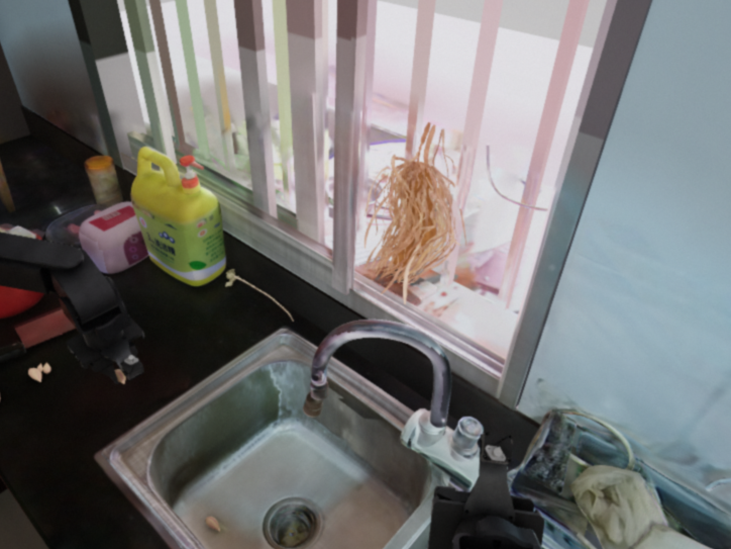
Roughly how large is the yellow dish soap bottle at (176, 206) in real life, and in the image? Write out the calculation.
Physical span ≈ 28.9 cm
Opposite edges: (158, 150), (202, 285)
Span in pixels = √((202 - 158)² + (285 - 150)²) = 142 px
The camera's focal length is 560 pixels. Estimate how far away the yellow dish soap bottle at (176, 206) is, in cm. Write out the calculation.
Distance = focal length · physical span / span in pixels = 560 · 28.9 / 142 = 114.0 cm
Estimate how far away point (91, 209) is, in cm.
145.5
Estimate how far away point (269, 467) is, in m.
1.115
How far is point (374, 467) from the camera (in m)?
1.076
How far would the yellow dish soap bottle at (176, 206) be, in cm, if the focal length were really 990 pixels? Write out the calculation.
Distance = focal length · physical span / span in pixels = 990 · 28.9 / 142 = 201.5 cm
